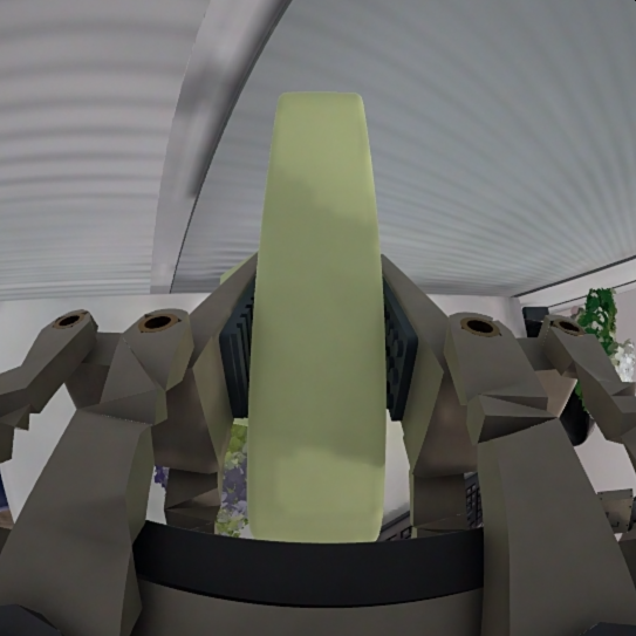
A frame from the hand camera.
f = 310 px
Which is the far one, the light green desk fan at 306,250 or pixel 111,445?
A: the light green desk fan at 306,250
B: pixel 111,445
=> A: the light green desk fan at 306,250
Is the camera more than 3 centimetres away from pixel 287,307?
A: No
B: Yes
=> B: Yes
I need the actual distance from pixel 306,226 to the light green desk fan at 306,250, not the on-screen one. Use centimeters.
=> 0.6 centimetres
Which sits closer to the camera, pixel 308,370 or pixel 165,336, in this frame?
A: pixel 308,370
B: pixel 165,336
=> B: pixel 165,336
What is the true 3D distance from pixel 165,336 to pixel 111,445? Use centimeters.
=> 1.9 centimetres
